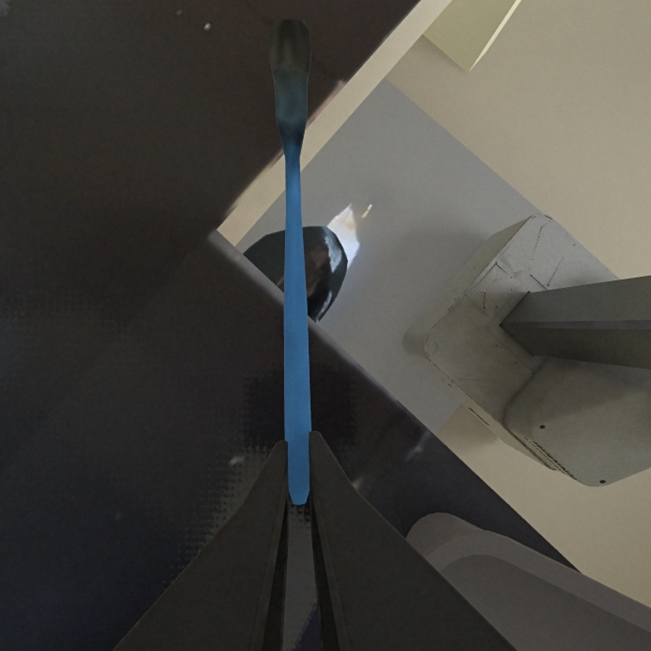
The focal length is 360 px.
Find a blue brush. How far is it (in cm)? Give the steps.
Pixel: (289, 32)
Opposite edges: (290, 19), (290, 497)
Size in pixels = 497 - 19 = 478 px
Actual size ≈ 14.6 cm
Depth = focal length * actual size / size in pixels = 360 * 14.6 / 478 = 11.0 cm
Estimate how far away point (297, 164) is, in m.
0.111
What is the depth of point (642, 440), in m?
0.734
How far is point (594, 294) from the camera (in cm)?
69.0
